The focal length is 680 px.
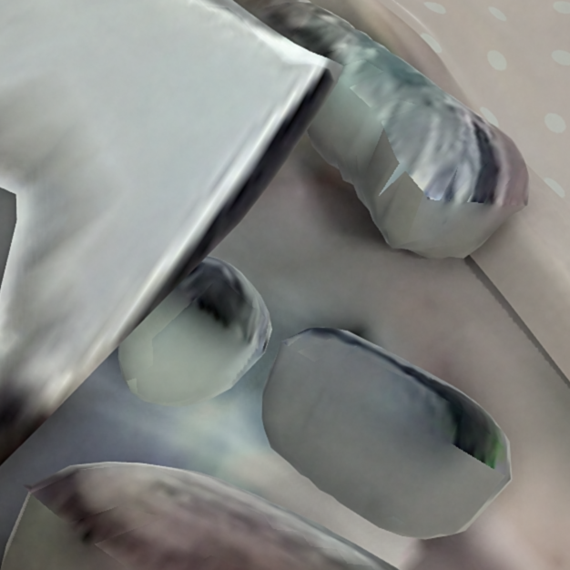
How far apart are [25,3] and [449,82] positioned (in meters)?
0.14

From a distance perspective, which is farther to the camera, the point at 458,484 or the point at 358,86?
the point at 358,86

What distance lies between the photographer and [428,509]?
0.480 feet

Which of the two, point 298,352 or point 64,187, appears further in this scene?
point 298,352

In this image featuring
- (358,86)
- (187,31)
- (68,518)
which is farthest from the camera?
(358,86)

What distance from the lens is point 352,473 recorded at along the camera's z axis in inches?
5.70

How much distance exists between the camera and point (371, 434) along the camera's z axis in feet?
0.47

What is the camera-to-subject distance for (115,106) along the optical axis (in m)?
0.12

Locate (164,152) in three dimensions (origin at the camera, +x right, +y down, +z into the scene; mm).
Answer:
(-22, -24, 124)

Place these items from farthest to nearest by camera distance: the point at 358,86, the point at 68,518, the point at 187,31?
the point at 358,86, the point at 187,31, the point at 68,518

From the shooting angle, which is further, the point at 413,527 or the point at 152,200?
the point at 413,527

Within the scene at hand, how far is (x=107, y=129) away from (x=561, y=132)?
182 millimetres

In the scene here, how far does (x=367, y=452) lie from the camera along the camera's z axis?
5.65 inches

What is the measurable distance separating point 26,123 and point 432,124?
0.11m

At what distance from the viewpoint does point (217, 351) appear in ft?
0.48

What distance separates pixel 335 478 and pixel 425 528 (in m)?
0.03

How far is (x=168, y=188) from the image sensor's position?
12.2cm

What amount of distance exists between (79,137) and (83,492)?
0.202ft

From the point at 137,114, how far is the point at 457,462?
0.10 metres

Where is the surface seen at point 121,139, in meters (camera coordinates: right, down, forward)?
(-0.030, -0.026, 0.123)

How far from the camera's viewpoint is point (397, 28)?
224 mm

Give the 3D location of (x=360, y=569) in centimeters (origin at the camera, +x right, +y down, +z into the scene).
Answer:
(1.3, 4.9, 11.7)

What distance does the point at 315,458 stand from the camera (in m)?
0.15
